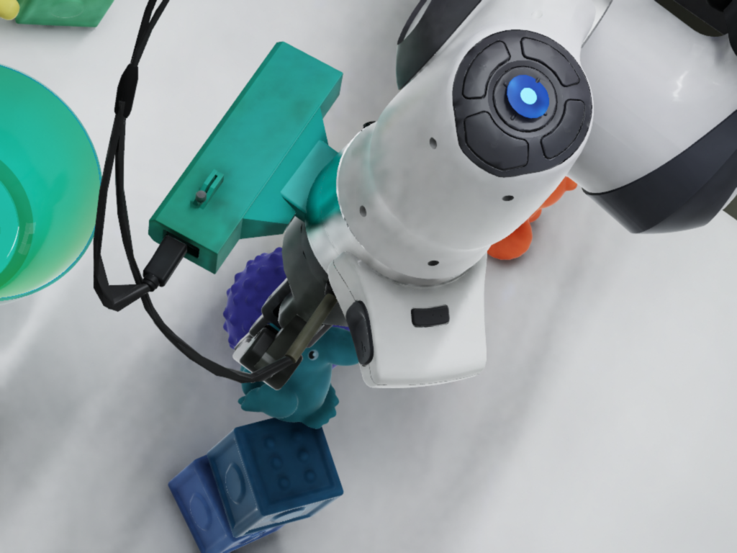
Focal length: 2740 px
range the surface at (136, 393) to the surface at (563, 30)	48cm
the dark blue block at (285, 487) observed depth	157cm
camera-nearest of the surface at (532, 325) and the surface at (601, 205)	the surface at (601, 205)
the surface at (535, 353) z-depth	179cm
depth to the surface at (586, 282)	182cm
distance from camera to the surface at (666, 188)	134cm
